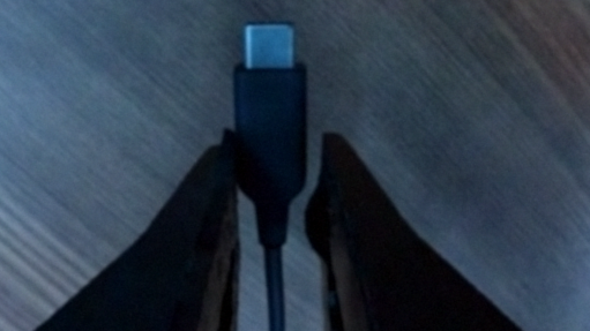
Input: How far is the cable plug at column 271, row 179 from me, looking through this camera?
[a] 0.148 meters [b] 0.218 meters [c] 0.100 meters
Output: c
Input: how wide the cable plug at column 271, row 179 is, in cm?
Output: 1.2 centimeters
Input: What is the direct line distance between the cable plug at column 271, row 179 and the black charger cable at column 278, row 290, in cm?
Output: 2.4 centimeters
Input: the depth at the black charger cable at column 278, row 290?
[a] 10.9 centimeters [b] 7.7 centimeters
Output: a
